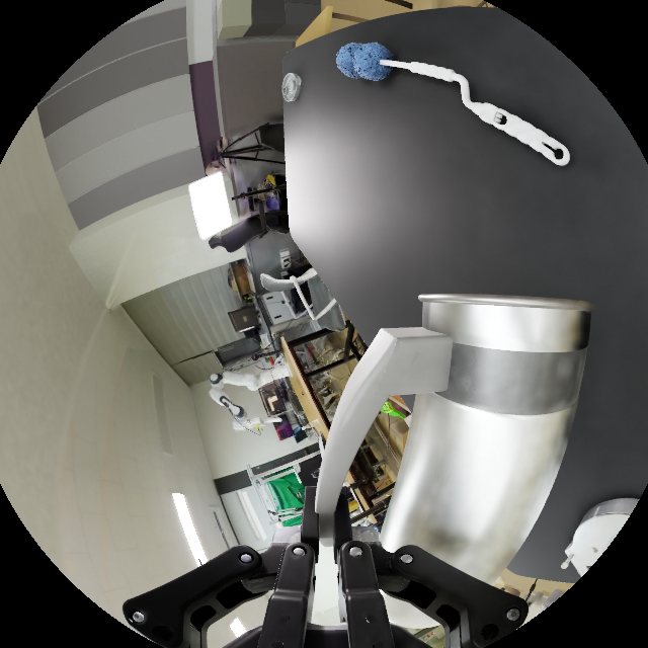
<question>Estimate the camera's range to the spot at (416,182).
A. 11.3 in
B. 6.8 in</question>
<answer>A.</answer>
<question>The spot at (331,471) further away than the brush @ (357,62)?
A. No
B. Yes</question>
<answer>A.</answer>
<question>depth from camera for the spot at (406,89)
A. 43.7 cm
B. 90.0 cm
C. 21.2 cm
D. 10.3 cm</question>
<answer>C.</answer>
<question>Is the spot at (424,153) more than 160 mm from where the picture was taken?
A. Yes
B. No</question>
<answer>A.</answer>
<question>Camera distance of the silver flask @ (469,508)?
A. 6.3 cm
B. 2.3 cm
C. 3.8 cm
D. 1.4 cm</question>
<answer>A.</answer>
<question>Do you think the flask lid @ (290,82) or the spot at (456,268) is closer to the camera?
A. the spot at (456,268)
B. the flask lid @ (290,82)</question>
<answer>A.</answer>
